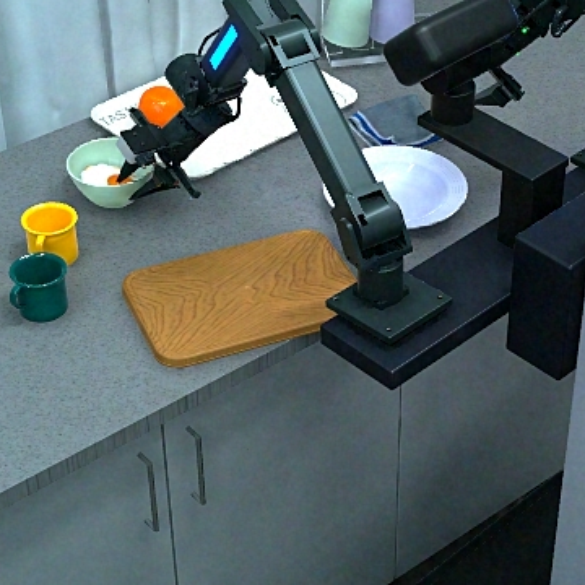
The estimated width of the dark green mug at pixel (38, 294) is eight centimetres.
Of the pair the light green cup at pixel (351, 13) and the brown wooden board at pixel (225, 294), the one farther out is the light green cup.
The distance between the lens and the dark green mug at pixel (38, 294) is two hundred twenty-six centimetres.
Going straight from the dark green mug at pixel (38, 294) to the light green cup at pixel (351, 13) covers eighty-five centimetres.
